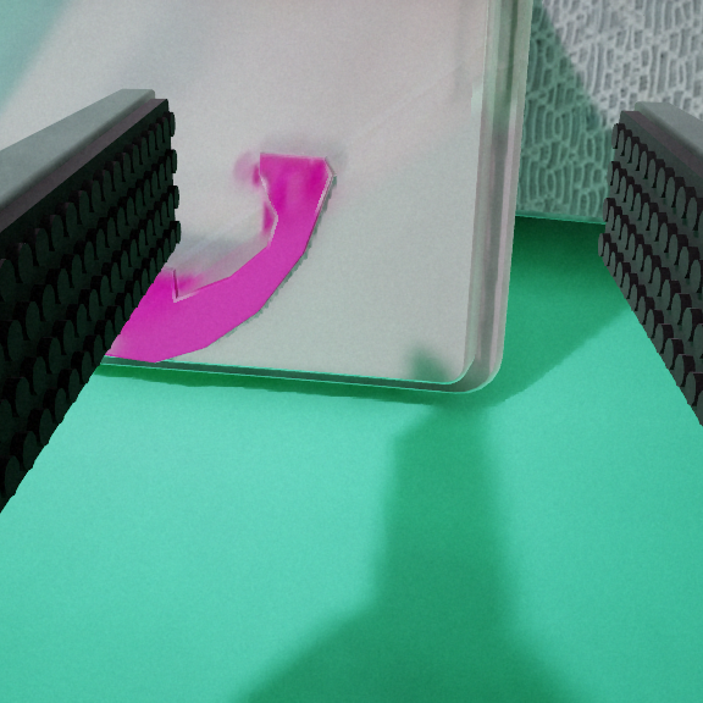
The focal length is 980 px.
> Give the lateral move that would center the gripper on the point at [510, 36]. [cm]
2.4 centimetres right
> From the hand camera, give the point at [510, 36]'s vertical offset from the gripper centerline. [cm]
1.0 centimetres up
> The point at [321, 76], left or right of the fingertips, and how much? [cm]
1.4 centimetres left
> How far ahead of your fingertips is the point at [513, 216], counting only the way the gripper faces? [cm]
7.5 centimetres
> Along the gripper frame's vertical axis, how far is the point at [513, 216] from where the gripper points? [cm]
2.7 centimetres down
